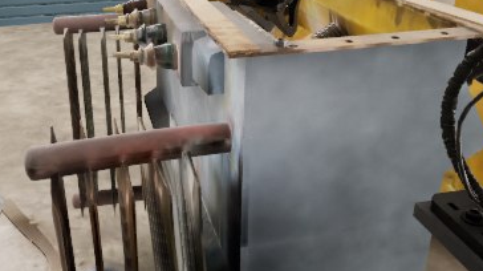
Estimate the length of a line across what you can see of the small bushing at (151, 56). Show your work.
Physical size ≈ 11.7 cm
Opposite edges: (112, 56), (177, 56)
Size in the image = 177 − 112 = 65 px
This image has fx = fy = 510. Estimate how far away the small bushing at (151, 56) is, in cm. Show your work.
Depth = focal length × physical size ÷ size in the image = 510 × 11.7 ÷ 65 = 91.8 cm
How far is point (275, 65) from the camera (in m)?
0.699
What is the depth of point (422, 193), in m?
0.828
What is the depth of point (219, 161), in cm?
88.1
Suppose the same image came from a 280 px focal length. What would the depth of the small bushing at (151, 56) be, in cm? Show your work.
Depth = focal length × physical size ÷ size in the image = 280 × 11.7 ÷ 65 = 50.4 cm
